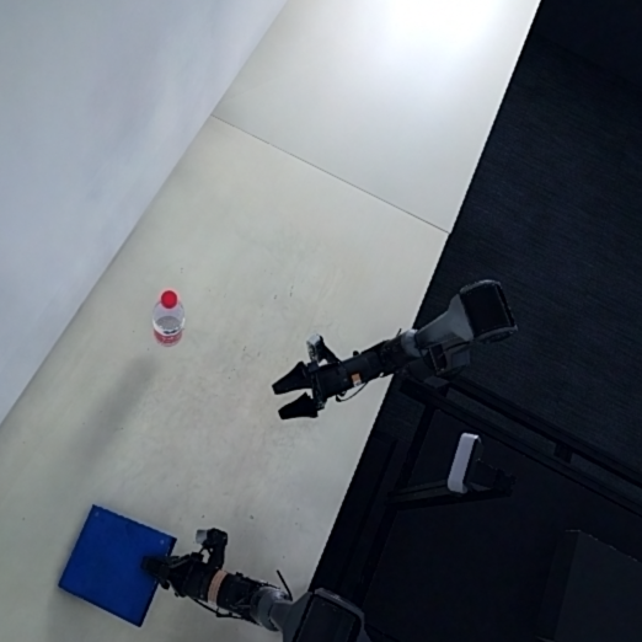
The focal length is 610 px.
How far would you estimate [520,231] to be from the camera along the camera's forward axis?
262.3 cm

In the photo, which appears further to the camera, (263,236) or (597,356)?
(597,356)

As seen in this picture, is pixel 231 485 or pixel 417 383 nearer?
pixel 231 485

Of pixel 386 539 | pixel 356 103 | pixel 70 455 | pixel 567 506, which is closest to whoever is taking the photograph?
pixel 70 455

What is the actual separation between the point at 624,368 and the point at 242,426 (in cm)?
182.1

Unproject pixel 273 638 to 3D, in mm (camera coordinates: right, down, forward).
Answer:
(-93, 612, 1209)

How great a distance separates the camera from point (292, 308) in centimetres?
144.3

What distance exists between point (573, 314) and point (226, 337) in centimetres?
170.3

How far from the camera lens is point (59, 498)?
3.918 ft

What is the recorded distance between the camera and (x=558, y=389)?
7.920 ft

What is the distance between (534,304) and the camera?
2.52 metres

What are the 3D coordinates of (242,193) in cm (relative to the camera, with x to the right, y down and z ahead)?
(-19.6, -31.9, 151.3)

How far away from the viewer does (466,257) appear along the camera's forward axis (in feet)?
8.25

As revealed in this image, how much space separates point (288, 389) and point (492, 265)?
64.29 inches

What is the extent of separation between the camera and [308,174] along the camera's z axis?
157.7 centimetres

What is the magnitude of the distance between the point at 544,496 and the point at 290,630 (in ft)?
2.70

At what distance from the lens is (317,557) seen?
50.28 inches
